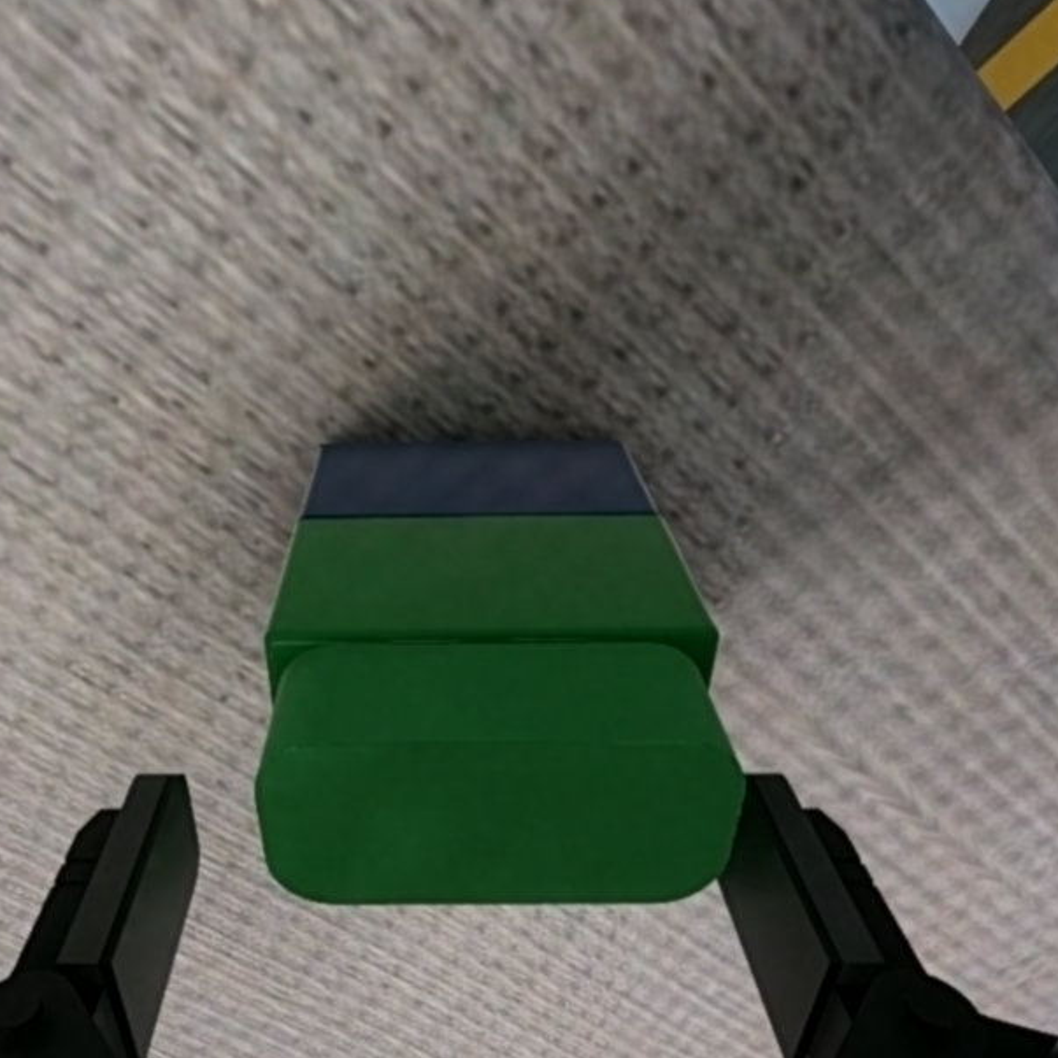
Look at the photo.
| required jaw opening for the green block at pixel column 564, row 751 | 56 mm |
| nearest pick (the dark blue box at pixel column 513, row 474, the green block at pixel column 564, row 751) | The green block |
